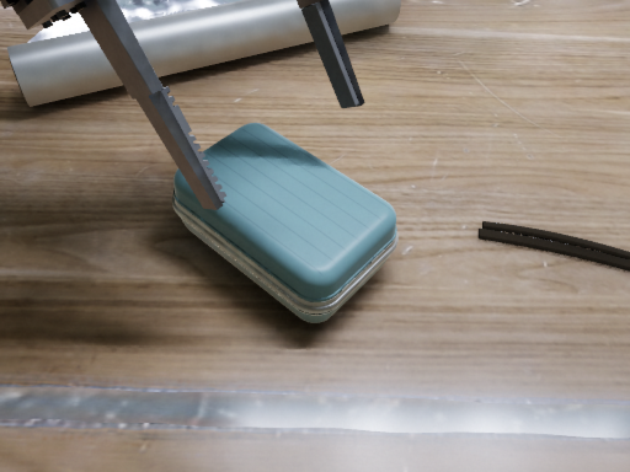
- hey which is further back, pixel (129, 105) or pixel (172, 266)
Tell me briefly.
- Pixel (129, 105) is deeper.
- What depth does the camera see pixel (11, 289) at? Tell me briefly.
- Close to 317 mm.
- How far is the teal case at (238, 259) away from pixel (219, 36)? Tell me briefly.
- Estimated: 209 mm.
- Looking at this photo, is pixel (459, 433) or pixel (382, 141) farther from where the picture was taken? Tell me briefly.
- Pixel (382, 141) is deeper.
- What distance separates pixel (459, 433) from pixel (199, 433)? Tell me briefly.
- The distance is about 125 mm.
